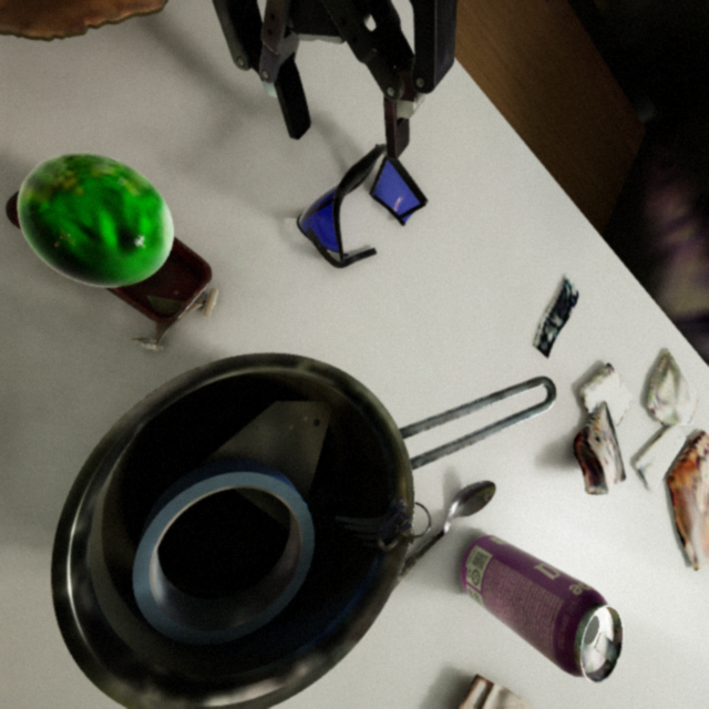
Query: What distance is the green ball located at (69, 206) from the camera at? I need it in centimeters. Leave out the unit.
Result: 15.9
Query: What distance is the sunglasses located at (326, 213) from the camera at? I need it in centimeters. Leave out the unit.
Result: 26.6
Query: Between the purple can located at (531, 610) and the flat strip located at (555, 312), which is at greater depth?
Result: flat strip
Query: Let me know the depth of the surface at (424, 454). I need it in centimeters. Leave out the unit.
Result: 23.2
Query: How far away does the red trolley located at (189, 274) sit from the point where this was shot? I need it in centimeters. Leave out the unit.
Result: 24.0
